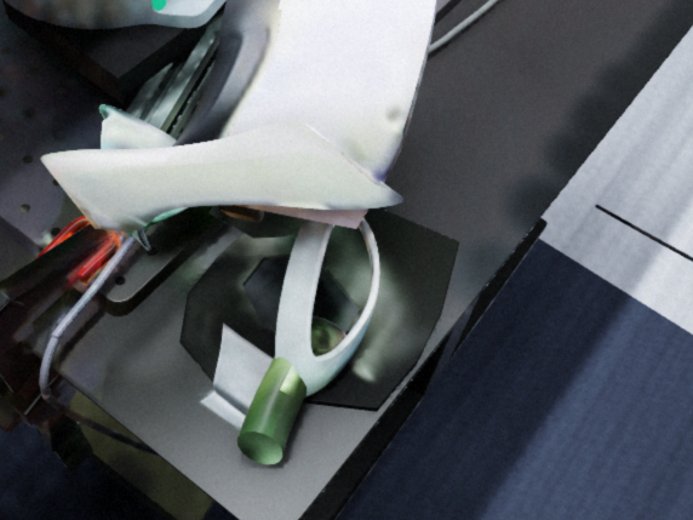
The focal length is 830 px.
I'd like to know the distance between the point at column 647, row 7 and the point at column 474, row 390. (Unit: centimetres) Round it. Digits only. 85
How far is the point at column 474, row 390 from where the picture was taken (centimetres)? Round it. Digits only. 139
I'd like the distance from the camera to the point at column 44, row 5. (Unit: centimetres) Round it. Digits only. 51
